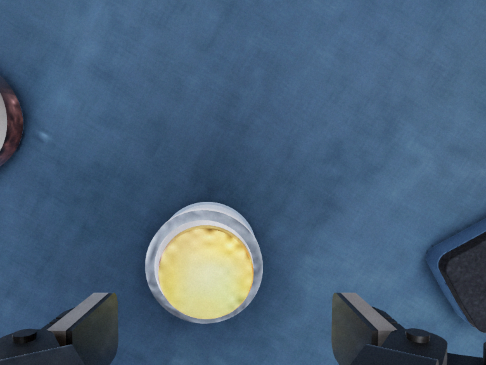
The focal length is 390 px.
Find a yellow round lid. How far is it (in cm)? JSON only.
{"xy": [202, 270], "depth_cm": 19.4}
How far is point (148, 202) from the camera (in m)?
0.235
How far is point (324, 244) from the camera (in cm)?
23.9
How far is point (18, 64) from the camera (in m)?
0.221
